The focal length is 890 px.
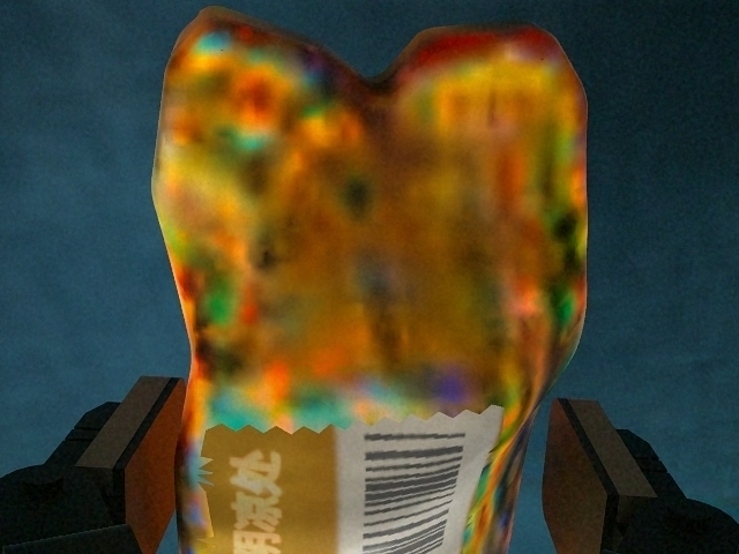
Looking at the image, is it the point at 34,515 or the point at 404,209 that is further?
the point at 404,209

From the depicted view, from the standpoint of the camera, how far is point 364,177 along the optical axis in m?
0.122

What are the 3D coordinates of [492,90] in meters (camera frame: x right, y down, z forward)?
(0.016, -0.024, 0.113)

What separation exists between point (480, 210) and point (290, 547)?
0.056m

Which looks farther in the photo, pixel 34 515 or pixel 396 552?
pixel 396 552

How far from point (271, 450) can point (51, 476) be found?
0.094 feet

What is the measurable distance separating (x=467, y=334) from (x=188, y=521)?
5.0 centimetres

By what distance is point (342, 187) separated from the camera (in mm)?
122

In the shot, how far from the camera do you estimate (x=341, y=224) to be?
0.124 m

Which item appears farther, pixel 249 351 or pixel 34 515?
pixel 249 351

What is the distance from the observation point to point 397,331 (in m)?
0.122

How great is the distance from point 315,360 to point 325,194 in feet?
0.075

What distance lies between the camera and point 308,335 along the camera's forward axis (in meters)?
0.122

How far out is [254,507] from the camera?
0.412 ft

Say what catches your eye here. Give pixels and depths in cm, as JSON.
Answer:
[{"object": "golden biscuit packet", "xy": [296, 209], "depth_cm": 12.2}]

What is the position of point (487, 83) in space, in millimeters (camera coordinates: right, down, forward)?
(15, -25, 113)

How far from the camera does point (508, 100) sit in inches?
4.48

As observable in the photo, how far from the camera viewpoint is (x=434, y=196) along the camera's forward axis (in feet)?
0.398
